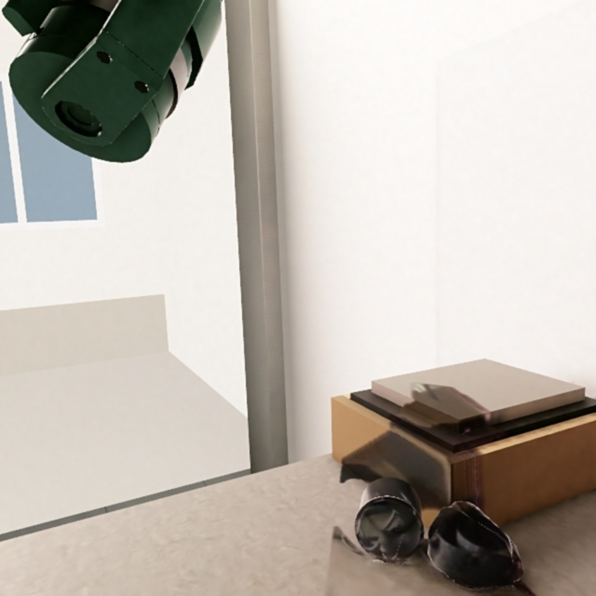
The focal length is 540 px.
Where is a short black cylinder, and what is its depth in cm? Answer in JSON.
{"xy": [401, 537], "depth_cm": 55.0}
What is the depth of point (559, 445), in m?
0.603
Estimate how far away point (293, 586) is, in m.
0.492
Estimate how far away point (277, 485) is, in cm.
67.6
